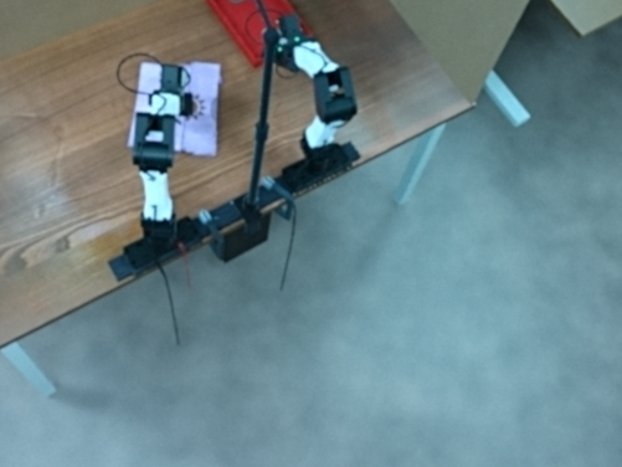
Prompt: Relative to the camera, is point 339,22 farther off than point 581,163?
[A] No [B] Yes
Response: A

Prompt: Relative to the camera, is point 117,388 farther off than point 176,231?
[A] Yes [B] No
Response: A

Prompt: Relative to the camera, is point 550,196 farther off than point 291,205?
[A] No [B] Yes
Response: B

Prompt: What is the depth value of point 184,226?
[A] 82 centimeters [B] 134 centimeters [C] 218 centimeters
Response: C

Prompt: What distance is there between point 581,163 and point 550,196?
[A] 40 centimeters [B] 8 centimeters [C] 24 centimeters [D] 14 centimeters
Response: C

